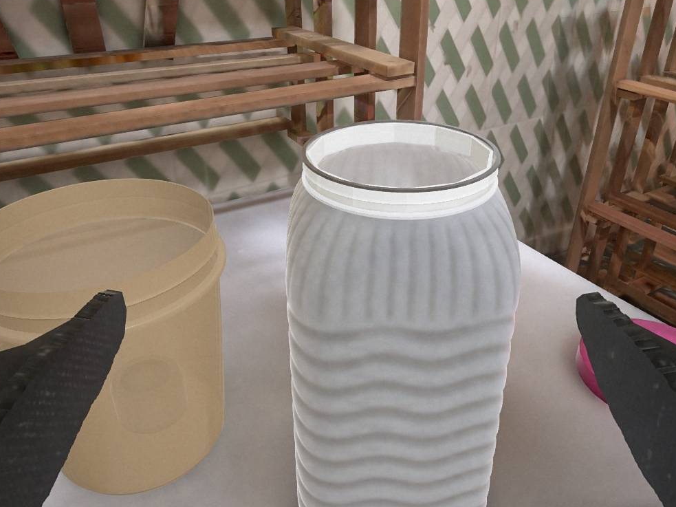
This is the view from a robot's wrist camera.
The range from the camera to the white ribbed jar located at x=423, y=369 is 0.25 metres.
From the viewpoint of this photo, the wooden shelf rack located at x=371, y=65 is 0.59 metres away.
In this photo, of the spot at pixel x=313, y=411 and the spot at pixel x=39, y=428, the one closer to the camera is the spot at pixel x=39, y=428.
Checking the spot at pixel x=322, y=253 against the spot at pixel x=670, y=457, the one with less depth is the spot at pixel x=670, y=457.
